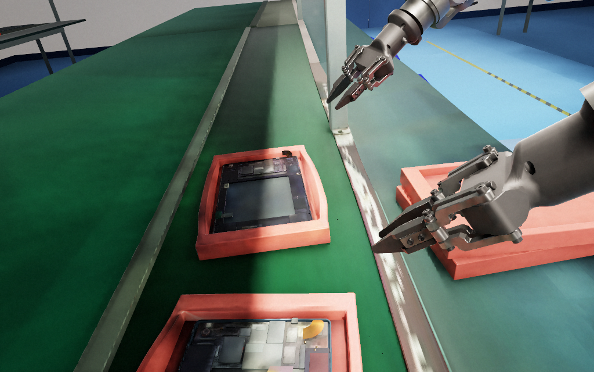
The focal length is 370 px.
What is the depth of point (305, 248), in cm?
59.4
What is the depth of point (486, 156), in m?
0.29
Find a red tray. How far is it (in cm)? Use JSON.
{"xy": [275, 238], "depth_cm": 58.0}
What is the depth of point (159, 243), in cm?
62.4
